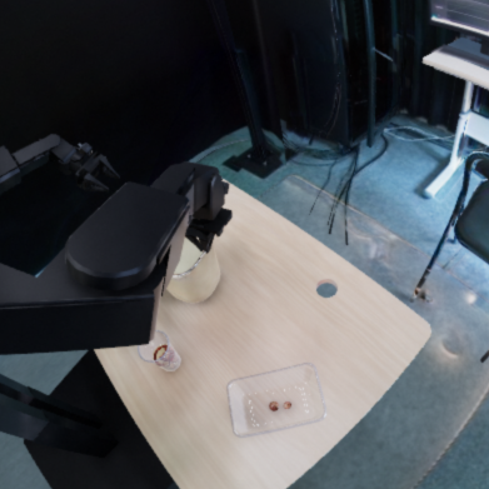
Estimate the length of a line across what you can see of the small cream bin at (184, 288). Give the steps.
Real span ≈ 12.7 cm
Edge pixels: (176, 298), (218, 264)
Apparent span = √((218 − 176)² + (298 − 264)²) = 54 px
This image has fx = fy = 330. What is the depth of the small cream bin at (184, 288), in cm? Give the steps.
Depth = focal length × real span ÷ apparent span = 330 × 12.7 ÷ 54 = 77.6 cm
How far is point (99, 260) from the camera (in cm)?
25.6
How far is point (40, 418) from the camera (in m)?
0.683
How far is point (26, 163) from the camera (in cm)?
79.0
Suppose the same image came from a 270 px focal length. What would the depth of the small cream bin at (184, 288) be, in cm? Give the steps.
Depth = focal length × real span ÷ apparent span = 270 × 12.7 ÷ 54 = 63.5 cm
